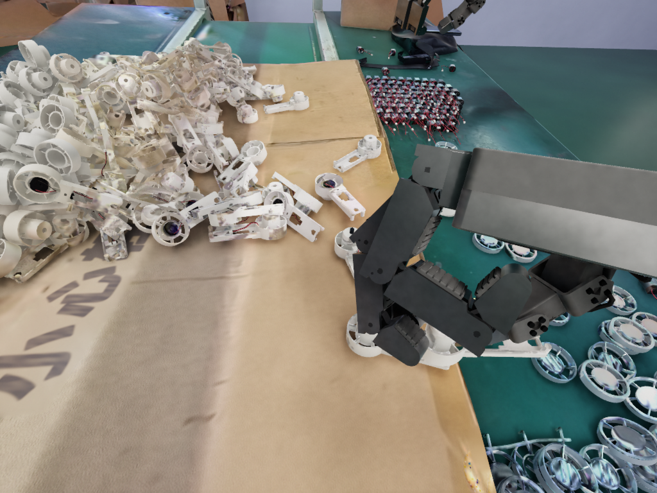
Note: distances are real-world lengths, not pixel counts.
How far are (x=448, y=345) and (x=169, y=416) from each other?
0.712 ft

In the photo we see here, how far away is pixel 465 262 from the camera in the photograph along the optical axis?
0.415m

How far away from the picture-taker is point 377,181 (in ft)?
1.638

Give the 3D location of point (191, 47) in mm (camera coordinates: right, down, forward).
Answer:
(-269, -391, 645)

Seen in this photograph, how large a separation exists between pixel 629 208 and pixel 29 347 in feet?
1.405

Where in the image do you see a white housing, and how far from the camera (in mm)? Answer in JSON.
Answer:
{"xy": [333, 183], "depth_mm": 454}

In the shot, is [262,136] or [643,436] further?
[262,136]

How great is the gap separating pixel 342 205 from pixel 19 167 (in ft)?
1.252

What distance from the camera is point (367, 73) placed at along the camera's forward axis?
0.840 metres

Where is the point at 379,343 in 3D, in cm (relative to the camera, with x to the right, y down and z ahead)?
(3.2, 6.0, 20.4)

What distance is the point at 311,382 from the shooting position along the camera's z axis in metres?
0.276

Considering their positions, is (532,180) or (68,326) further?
(68,326)

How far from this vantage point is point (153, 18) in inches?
44.78

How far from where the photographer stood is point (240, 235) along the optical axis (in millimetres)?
389

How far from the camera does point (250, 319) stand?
32.0 centimetres

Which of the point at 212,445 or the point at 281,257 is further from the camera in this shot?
the point at 281,257

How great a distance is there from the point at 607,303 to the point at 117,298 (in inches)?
16.21

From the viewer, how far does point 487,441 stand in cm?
27.1
